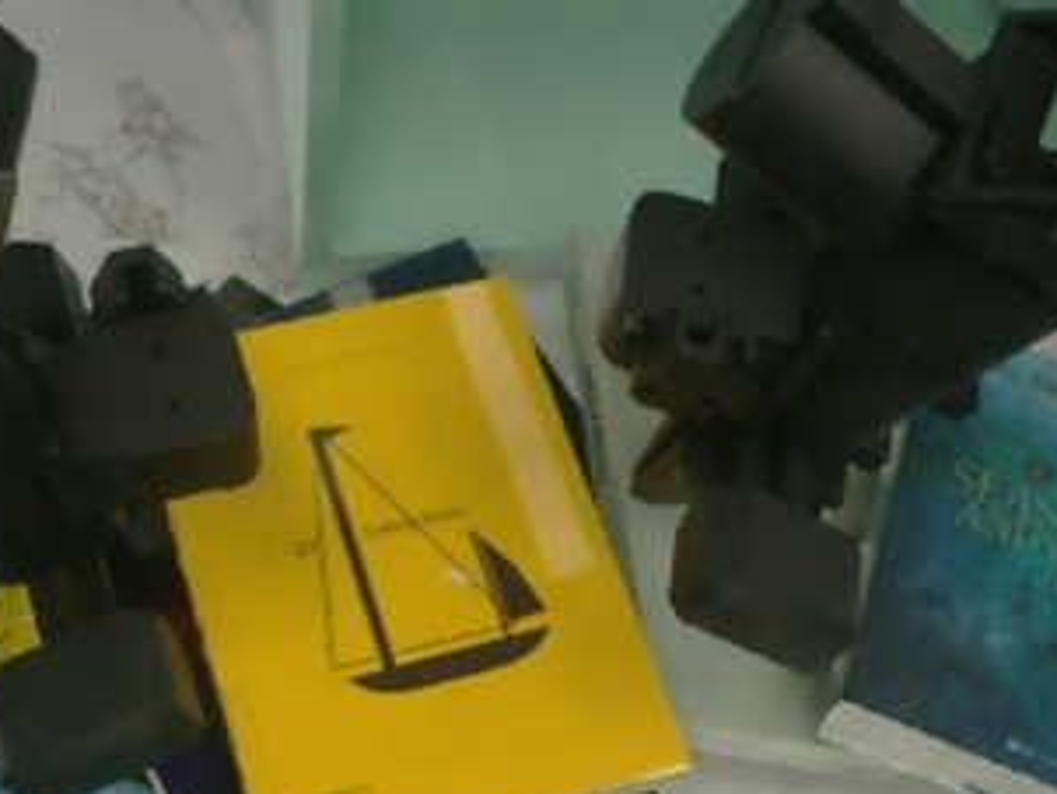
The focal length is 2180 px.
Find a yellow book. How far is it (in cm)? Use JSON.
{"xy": [365, 575], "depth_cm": 77.1}
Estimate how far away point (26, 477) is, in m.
0.624
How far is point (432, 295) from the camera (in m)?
0.829
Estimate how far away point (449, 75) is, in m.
0.961
